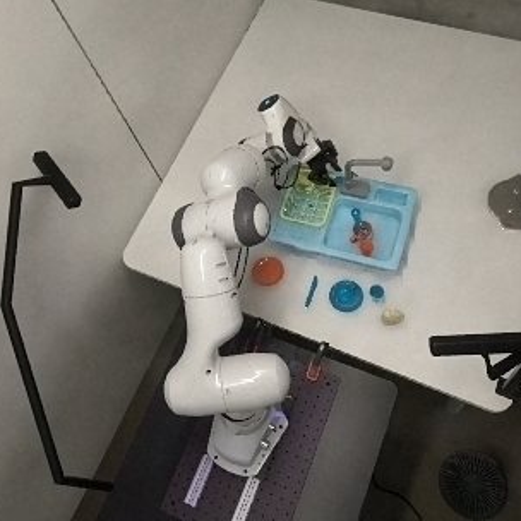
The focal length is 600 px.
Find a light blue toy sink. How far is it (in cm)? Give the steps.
Pixel: (357, 191)
Edges: (332, 256), (356, 159)
Size in pixels = sqrt((356 - 332)^2 + (256 - 159)^2) = 100 px
Physical size: about 28.5 cm
Depth = focal length * physical size / size in pixels = 600 * 28.5 / 100 = 171.0 cm
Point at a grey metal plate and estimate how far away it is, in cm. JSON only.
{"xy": [518, 211], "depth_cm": 175.7}
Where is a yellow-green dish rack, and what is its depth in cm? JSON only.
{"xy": [300, 175], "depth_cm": 188.6}
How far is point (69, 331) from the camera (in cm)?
182.8
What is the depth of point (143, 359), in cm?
238.6
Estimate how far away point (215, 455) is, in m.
1.479
